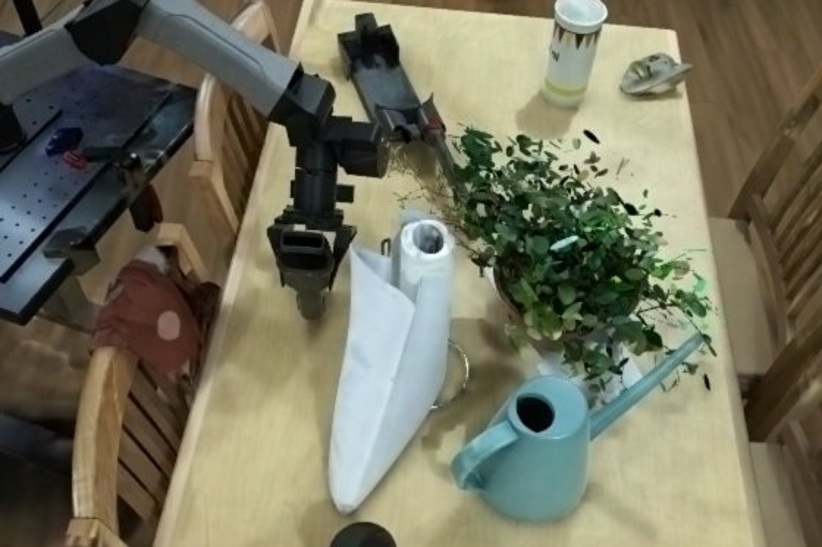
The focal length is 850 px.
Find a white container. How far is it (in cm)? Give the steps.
Position in the image: (583, 40)
Edge pixels: (549, 46), (595, 53)
Size in the image = √((595 − 549)² + (53 − 46)²) = 47 px
Actual size ≈ 8.0 cm
Depth = focal length × actual size ÷ size in the image = 850 × 8.0 ÷ 47 = 144.7 cm
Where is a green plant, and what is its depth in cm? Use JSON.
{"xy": [548, 274], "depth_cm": 105.6}
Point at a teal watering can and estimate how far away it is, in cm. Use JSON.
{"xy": [542, 459], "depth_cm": 96.4}
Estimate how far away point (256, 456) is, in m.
1.085
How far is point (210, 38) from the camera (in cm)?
101.7
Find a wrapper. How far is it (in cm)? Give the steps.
Position in the image: (634, 81)
Edge pixels: (619, 84), (687, 64)
Size in the image = √((687 − 619)² + (84 − 64)²) = 71 px
Actual size ≈ 12.7 cm
Depth = focal length × actual size ÷ size in the image = 850 × 12.7 ÷ 71 = 152.0 cm
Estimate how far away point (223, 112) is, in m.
1.385
